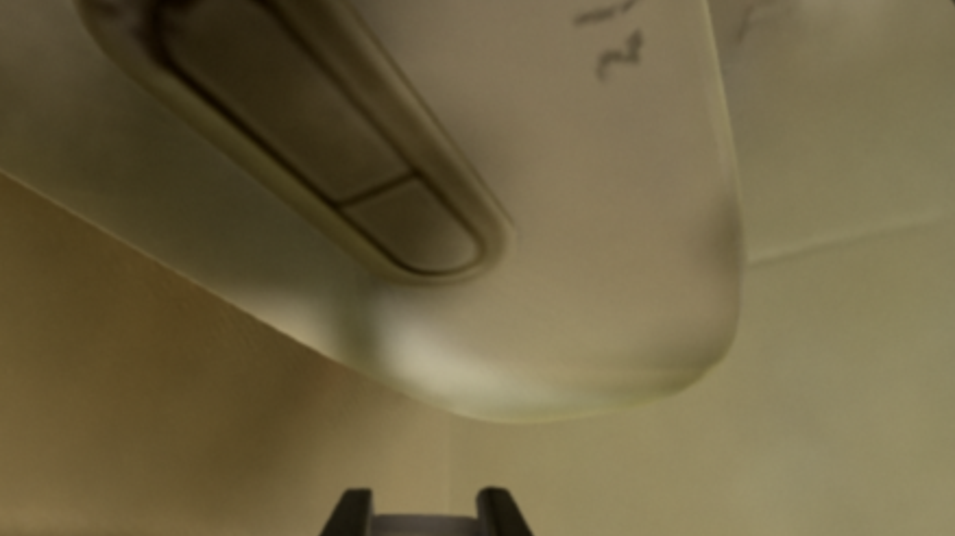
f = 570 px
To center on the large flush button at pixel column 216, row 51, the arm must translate left.
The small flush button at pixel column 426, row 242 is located 7.3 centimeters from the end effector's fingertips.
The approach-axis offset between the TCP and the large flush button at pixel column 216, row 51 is 4.5 centimeters.
